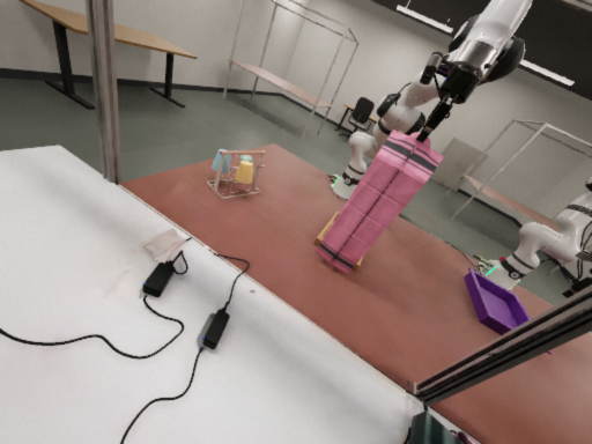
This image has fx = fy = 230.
the power brick near (214, 328) distance from viewpoint	21.7 inches
line length the pale crumpled sheet near (162, 248) to the yellow cup near (242, 171)	17.8 inches
sensor-to-hand towel near (377, 199) distance	28.7 inches
depth at the pale crumpled sheet near (162, 248)	27.3 inches
the surface at (293, 341) z distance from camera	25.0 inches
